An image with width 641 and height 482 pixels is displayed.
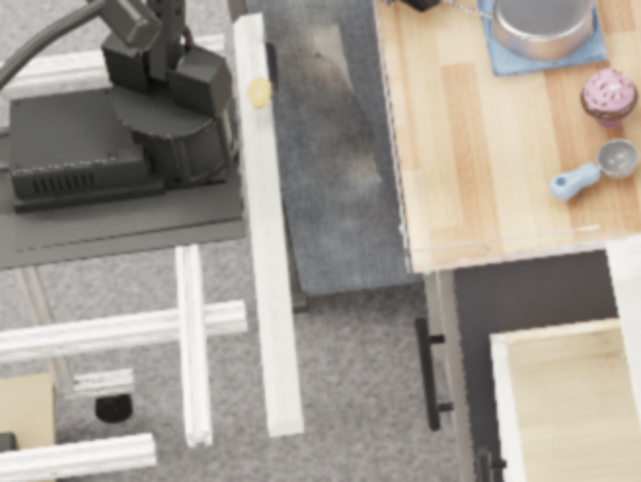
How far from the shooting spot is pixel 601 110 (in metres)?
2.15

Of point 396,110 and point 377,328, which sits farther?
point 377,328

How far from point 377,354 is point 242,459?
0.20m

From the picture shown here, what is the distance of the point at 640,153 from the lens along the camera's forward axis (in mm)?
2156

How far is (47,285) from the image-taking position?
9.538ft

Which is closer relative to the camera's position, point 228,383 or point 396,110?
point 396,110

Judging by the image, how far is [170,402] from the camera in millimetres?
2784

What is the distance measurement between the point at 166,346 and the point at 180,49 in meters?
0.78

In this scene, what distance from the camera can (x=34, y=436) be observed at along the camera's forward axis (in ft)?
8.76

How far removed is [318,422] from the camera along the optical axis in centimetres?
274.5

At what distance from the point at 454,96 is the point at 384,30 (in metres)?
0.11

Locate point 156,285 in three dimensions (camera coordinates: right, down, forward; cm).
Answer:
(-19.1, 5.2, 288.9)

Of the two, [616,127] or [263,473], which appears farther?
[263,473]

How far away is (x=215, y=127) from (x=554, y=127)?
0.30 meters

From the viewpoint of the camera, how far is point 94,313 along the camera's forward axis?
113.17 inches

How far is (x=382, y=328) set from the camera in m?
2.81

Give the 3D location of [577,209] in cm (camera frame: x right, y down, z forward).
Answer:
(22.2, -2.7, 212.5)
